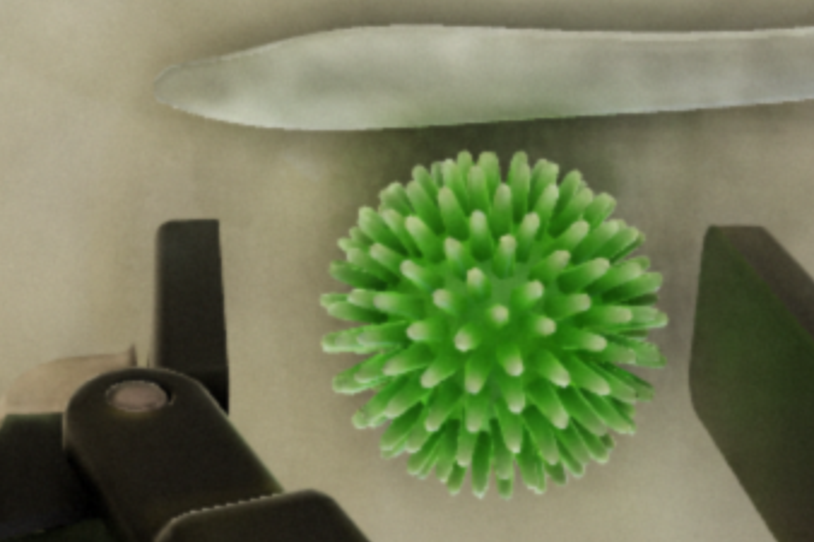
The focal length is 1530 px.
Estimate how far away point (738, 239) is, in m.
0.159
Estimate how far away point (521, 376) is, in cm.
15.7
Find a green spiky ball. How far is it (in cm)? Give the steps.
Location: (453, 381)
Opposite edges: (494, 154), (494, 471)
Apparent span = 471 - 154 = 317 px
True span ≈ 3.5 cm
Depth = focal length × true span / apparent span = 1530 × 3.5 / 317 = 16.9 cm
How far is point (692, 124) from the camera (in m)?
0.180
